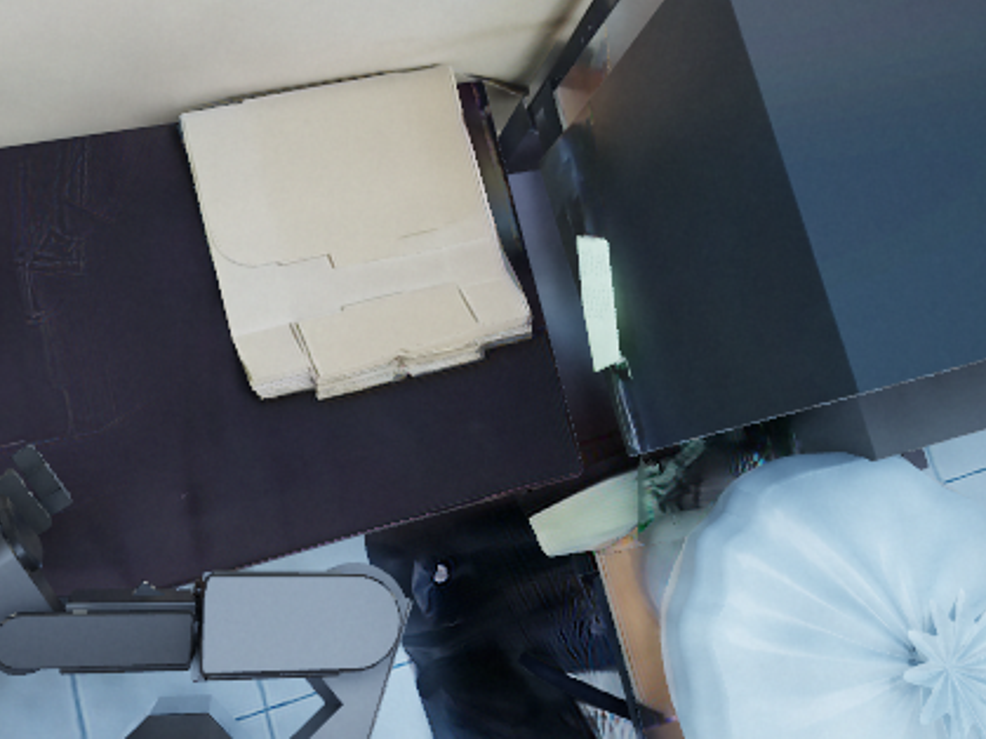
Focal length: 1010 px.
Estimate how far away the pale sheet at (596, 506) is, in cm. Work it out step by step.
True size ≈ 17.6 cm
Endpoints: (534, 533), (637, 490)
Size in pixels = √((637 - 534)² + (533 - 490)²) = 112 px
Depth = focal length × true size / size in pixels = 1010 × 17.6 / 112 = 158.7 cm
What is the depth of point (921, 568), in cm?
129.2
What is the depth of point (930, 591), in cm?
127.3
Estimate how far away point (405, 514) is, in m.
1.20
